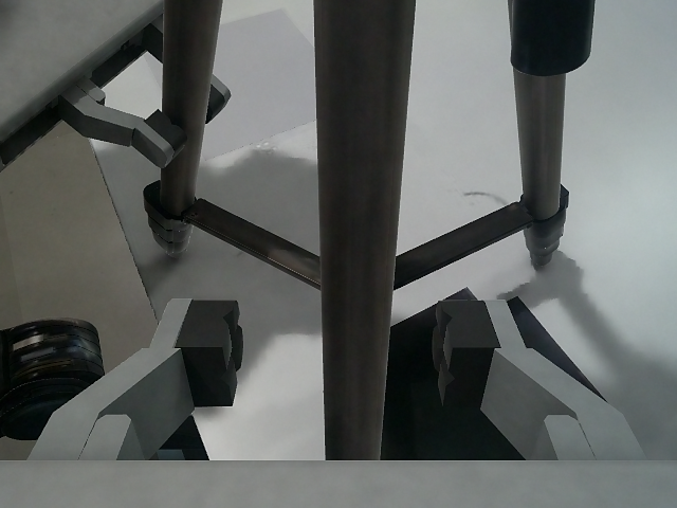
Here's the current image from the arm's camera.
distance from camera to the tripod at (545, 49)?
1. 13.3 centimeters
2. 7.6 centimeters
1.
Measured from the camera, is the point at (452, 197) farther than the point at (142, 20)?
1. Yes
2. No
1.
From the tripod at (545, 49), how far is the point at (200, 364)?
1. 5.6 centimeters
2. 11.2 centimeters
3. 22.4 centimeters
2.
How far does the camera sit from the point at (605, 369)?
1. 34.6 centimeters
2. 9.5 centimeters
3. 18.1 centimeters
1.
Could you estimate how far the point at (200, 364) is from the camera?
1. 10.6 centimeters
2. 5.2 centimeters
1.
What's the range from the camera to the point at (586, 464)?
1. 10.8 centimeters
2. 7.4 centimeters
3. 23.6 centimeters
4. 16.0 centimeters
2.
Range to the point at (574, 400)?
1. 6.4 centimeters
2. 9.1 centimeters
2.
